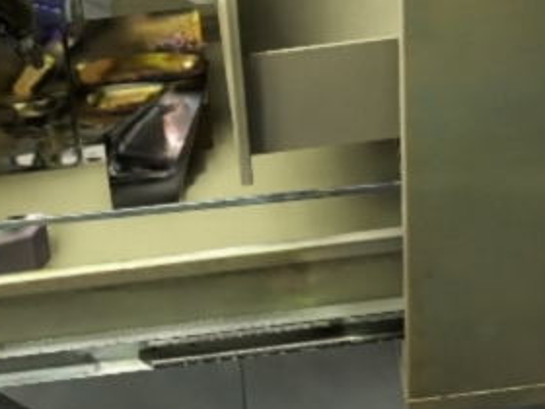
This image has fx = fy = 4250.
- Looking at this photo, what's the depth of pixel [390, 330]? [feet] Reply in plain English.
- Around 12.7 feet.
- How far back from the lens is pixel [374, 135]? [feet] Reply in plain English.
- About 11.8 feet.
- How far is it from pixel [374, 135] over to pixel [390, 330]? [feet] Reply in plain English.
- It's about 1.1 feet.
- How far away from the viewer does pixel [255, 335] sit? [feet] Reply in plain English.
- That's 12.6 feet.
